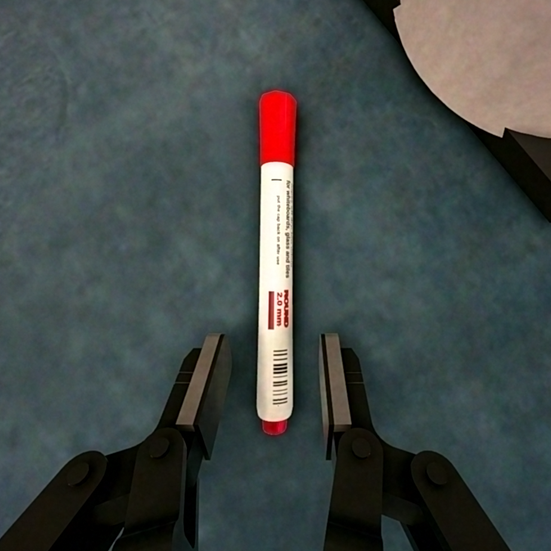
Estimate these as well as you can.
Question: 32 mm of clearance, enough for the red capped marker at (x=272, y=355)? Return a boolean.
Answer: True

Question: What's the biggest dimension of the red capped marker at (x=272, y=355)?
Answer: 115 mm.

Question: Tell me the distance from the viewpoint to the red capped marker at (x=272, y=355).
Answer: 130 mm.

